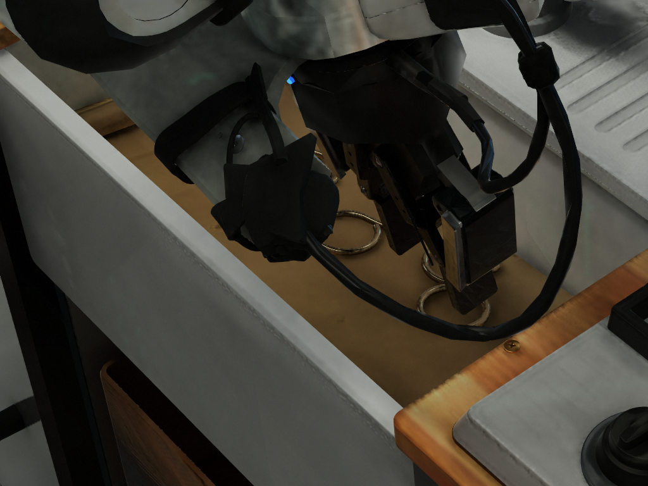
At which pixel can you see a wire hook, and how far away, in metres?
(426, 269), 0.960 metres

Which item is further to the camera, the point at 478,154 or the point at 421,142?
the point at 478,154

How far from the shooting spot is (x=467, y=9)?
0.743 m

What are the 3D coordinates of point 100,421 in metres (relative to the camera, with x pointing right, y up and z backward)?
(-0.136, -0.108, -1.185)

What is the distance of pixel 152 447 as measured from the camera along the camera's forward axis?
1.104 metres

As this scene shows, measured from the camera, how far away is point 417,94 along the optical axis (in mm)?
792

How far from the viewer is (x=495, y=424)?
0.748m

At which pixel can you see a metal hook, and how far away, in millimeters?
[373,243], 977 millimeters

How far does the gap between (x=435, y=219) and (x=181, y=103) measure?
0.140m

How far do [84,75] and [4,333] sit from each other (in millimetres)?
199

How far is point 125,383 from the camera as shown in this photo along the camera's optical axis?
1.143 meters

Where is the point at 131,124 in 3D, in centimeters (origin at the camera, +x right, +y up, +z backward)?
(-10.3, 6.4, -104.9)

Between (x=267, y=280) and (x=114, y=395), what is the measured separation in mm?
197

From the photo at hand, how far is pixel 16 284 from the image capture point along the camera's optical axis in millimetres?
1099

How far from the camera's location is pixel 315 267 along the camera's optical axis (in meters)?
0.966

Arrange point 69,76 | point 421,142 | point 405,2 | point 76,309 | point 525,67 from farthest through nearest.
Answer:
point 76,309 → point 69,76 → point 421,142 → point 405,2 → point 525,67

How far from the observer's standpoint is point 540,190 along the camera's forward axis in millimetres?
934

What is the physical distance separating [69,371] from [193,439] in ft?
1.063

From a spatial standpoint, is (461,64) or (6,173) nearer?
(461,64)
